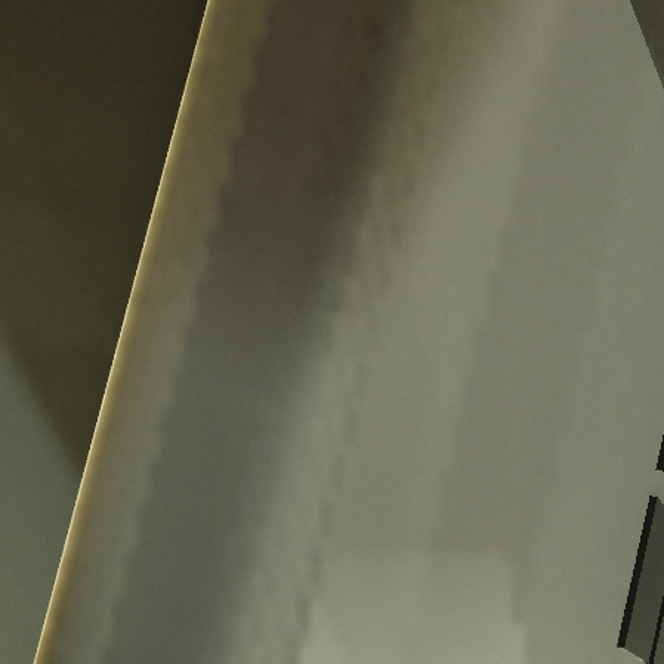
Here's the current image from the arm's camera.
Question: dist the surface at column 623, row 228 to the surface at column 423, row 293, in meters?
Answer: 0.050 m

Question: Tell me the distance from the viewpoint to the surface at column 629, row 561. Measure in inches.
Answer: 7.2 in

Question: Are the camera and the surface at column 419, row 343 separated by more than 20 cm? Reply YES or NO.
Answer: NO

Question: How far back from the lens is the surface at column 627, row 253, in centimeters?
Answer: 16.0 cm

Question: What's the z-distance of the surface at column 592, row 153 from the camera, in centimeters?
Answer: 14.2 cm

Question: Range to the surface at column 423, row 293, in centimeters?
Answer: 11.0 cm

